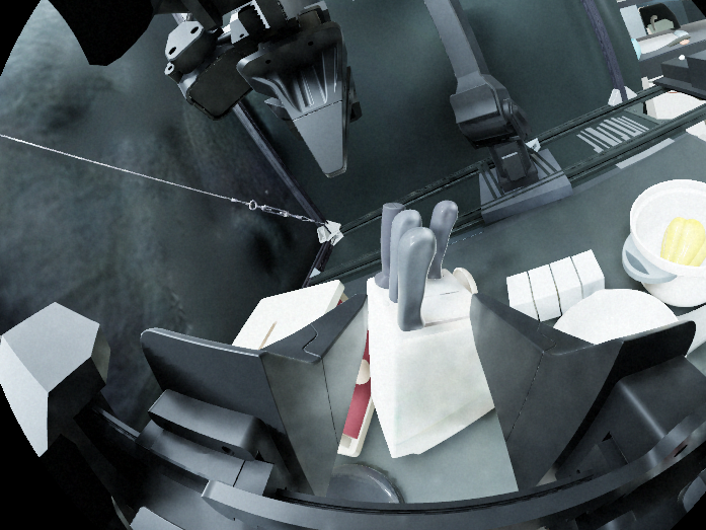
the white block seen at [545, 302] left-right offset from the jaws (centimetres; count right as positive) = +12.3
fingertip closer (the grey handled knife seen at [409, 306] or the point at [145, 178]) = grey handled knife seen at [409, 306]
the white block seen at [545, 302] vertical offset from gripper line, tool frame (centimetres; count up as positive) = -6.1
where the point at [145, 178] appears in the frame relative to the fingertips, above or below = above
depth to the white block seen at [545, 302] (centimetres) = 21.8
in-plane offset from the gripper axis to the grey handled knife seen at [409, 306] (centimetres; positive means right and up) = [-0.3, -1.5]
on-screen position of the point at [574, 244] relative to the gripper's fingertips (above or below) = above
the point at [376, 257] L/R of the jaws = left
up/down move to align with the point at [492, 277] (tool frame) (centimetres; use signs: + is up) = -7.9
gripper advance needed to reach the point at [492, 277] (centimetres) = 20.3
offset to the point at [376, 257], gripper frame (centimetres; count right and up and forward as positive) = [-4.4, -11.0, +35.2]
